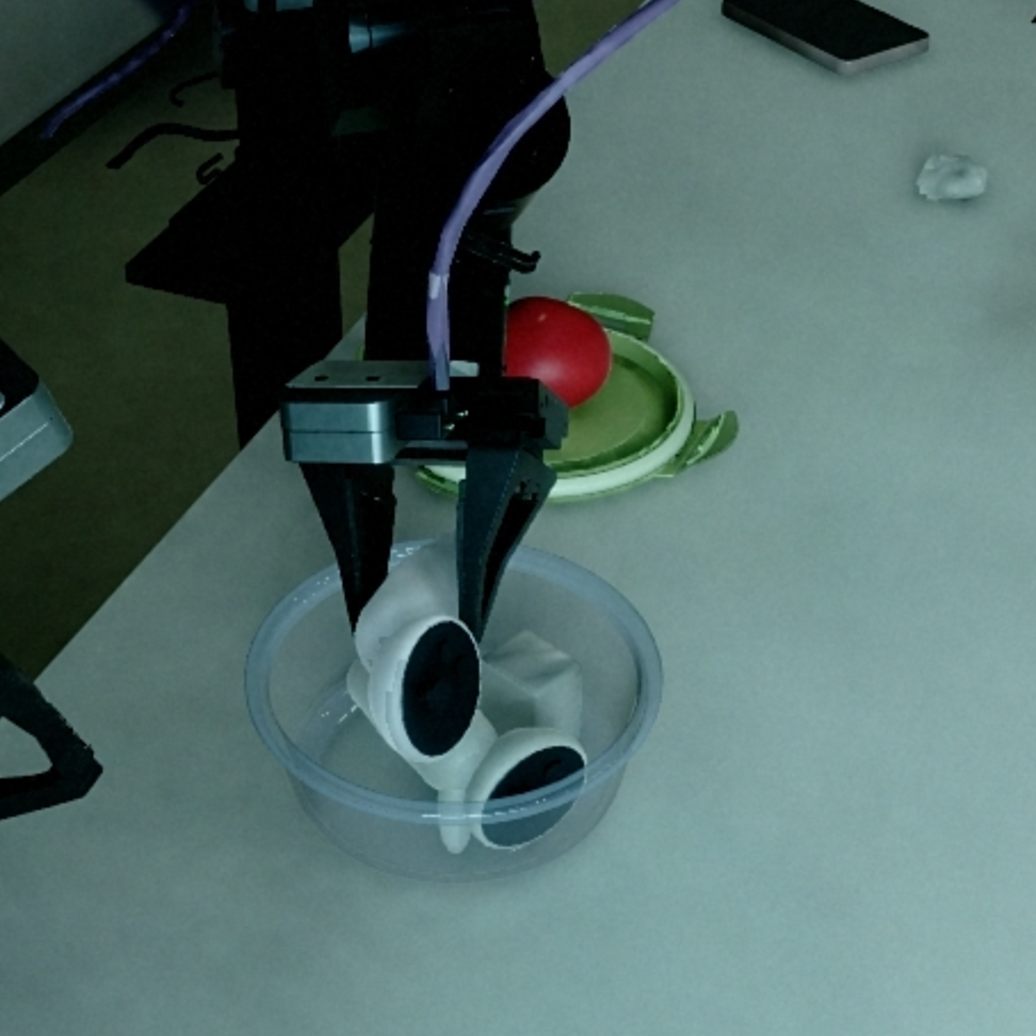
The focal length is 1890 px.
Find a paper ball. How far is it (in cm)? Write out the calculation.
Pixel: (945, 172)
Opposite edges: (919, 176), (987, 176)
Span in pixels = 987 - 919 = 68 px
Actual span ≈ 4.3 cm
Distance from the camera = focal length * actual span / span in pixels = 1890 * 4.3 / 68 = 119.5 cm
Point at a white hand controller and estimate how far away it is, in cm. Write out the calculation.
Pixel: (411, 710)
Opposite edges: (361, 661), (474, 639)
Span in pixels = sqrt((474 - 361)^2 + (661 - 639)^2) = 115 px
Actual span ≈ 4.5 cm
Distance from the camera = focal length * actual span / span in pixels = 1890 * 4.5 / 115 = 74.0 cm
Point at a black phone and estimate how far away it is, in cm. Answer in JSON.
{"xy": [818, 7], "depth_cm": 140.3}
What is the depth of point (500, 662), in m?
0.785
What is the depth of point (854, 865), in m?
0.758
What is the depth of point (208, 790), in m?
0.806
